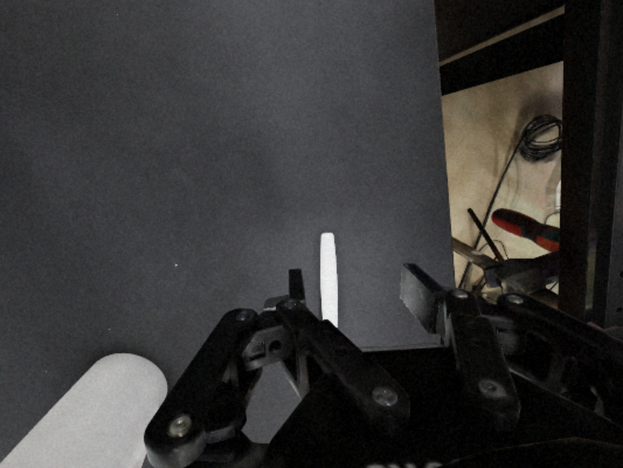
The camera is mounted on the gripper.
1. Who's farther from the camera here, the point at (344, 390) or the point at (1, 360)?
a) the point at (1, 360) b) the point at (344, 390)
a
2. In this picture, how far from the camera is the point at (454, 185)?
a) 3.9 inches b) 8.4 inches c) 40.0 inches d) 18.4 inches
c
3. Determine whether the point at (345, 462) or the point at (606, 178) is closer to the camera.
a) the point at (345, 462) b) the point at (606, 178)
a
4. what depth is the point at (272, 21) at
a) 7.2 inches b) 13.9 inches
a
